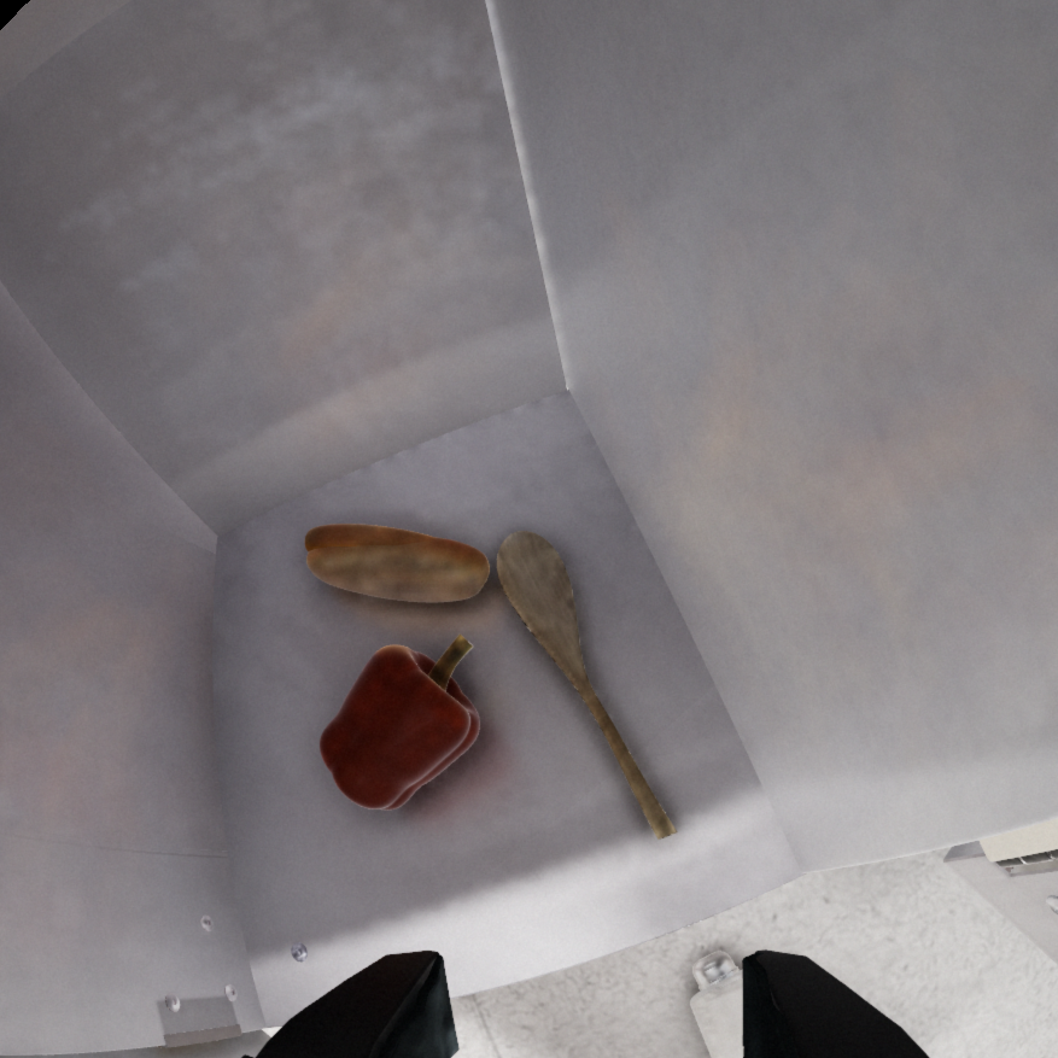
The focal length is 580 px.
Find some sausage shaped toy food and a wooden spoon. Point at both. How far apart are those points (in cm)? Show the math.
Sausage shaped toy food: pixel (367, 570), depth ≈ 23.9 cm
Wooden spoon: pixel (545, 603), depth ≈ 24.6 cm
Difference across the image ≈ 8.1 cm
Depth difference = 24.6 − 23.9 = 0.7 cm
Distance = √(difference across the image² + depth difference²) = √(8.1² + 0.7²) = 8.1 cm
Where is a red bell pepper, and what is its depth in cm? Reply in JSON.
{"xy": [437, 723], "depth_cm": 18.1}
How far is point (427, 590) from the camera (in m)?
0.24
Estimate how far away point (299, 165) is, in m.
0.16
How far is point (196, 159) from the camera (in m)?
0.14
